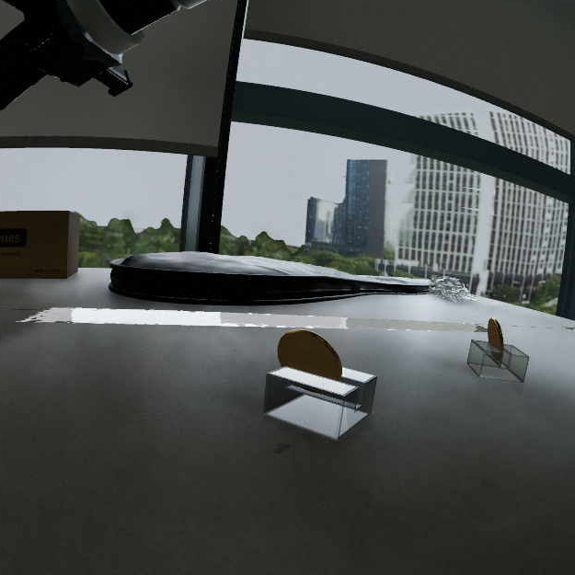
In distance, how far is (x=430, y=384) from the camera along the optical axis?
18.5 cm

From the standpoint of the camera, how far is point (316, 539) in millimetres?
72

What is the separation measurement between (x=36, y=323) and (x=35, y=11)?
18.4 cm

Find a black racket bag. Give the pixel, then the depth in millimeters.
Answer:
(134, 280), 349 millimeters

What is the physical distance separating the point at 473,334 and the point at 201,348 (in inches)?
9.59

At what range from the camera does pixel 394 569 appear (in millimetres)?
63

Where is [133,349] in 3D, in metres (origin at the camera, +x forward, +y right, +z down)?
(0.196, -0.079, 0.030)

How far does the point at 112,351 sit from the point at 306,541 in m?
0.149

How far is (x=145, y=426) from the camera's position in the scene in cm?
11.6

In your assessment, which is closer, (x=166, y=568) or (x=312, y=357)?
(x=166, y=568)

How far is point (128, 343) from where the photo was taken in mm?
205

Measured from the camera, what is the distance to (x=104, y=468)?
3.49 inches

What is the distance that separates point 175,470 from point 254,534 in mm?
31

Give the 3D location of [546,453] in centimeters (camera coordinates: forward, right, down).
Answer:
(11.4, 9.1, 5.5)

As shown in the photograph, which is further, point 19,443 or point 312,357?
point 312,357

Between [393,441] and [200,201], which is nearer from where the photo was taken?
[393,441]

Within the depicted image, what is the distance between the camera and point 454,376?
200 mm

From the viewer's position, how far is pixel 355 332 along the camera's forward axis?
291 millimetres
